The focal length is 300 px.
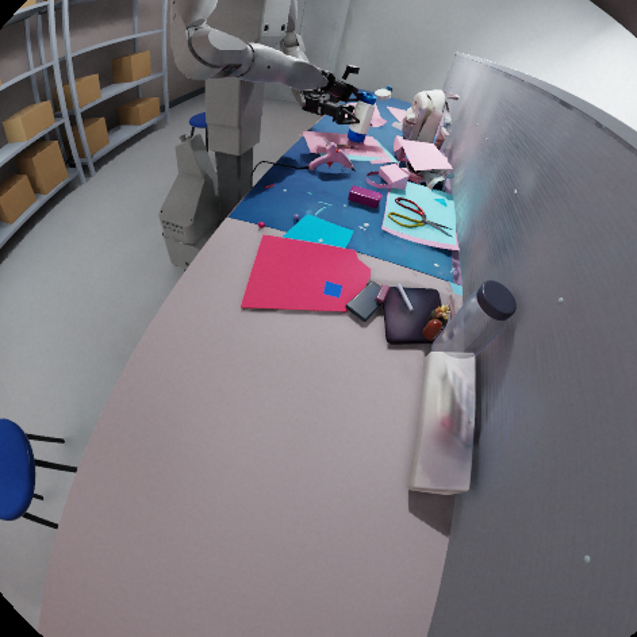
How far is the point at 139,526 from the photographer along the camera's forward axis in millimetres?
310

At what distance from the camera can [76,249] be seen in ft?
4.911

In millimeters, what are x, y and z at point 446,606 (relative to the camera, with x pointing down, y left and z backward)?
(412, -172, -260)

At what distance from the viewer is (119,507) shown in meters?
0.318

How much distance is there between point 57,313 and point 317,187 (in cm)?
154.6

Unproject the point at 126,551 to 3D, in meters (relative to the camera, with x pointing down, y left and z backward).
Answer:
(0.334, 0.283, -0.283)

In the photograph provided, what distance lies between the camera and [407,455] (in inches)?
16.89

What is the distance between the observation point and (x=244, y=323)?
52.7 centimetres

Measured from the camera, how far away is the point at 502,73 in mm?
557

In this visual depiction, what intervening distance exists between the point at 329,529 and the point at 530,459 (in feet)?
0.926

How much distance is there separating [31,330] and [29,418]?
51.3 centimetres

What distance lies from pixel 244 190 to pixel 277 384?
3.365 ft

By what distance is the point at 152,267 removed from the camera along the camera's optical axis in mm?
1497

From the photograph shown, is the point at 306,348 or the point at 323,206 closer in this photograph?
the point at 306,348

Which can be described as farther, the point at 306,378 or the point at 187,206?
the point at 187,206

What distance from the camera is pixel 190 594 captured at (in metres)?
0.267

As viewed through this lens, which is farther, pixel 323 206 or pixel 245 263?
pixel 323 206
